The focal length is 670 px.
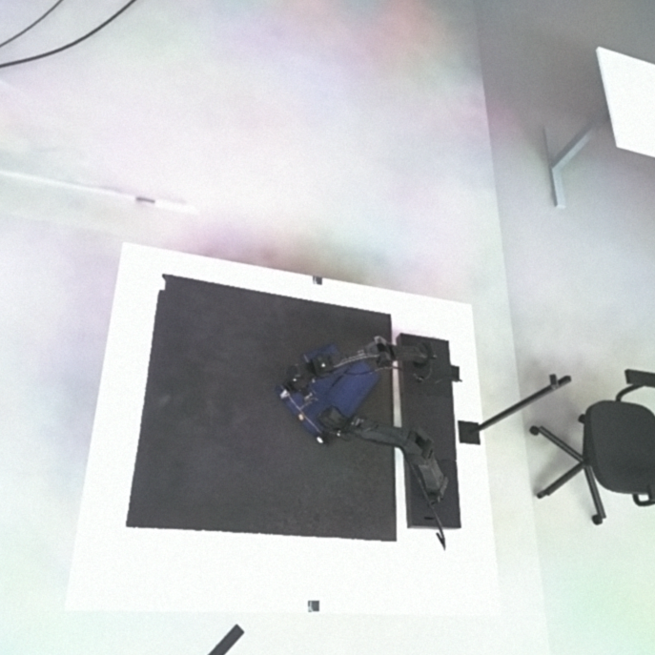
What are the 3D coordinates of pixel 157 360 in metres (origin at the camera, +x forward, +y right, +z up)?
(2.542, -0.642, -0.127)

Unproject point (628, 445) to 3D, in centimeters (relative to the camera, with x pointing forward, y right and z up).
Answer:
(338.7, 154.9, -60.8)

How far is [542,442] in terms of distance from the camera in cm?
380.8

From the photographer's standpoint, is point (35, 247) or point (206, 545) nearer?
point (206, 545)

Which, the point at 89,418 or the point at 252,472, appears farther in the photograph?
the point at 89,418

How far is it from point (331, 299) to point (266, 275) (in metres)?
0.299

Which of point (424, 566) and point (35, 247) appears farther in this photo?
point (35, 247)

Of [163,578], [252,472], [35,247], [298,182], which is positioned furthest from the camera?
[298,182]

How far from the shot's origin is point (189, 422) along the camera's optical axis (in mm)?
2480

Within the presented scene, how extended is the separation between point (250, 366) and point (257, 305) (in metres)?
0.275

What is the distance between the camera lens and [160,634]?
2.809 metres

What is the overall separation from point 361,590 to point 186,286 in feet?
4.447

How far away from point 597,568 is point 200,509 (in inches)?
93.31

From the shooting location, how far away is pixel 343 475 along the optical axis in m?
2.580

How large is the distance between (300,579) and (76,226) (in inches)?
84.67

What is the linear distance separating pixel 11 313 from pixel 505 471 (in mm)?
2659

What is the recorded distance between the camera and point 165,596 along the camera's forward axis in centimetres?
222.3

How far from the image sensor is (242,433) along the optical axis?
252.5 centimetres

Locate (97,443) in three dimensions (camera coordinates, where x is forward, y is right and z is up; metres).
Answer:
(2.361, -0.808, -0.410)

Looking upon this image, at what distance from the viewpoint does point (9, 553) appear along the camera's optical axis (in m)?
2.766

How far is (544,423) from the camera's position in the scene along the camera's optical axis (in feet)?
12.695

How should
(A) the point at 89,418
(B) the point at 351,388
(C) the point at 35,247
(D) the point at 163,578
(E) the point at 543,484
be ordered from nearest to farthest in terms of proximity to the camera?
(D) the point at 163,578
(B) the point at 351,388
(A) the point at 89,418
(C) the point at 35,247
(E) the point at 543,484

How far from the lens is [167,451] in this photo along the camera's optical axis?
2.411m
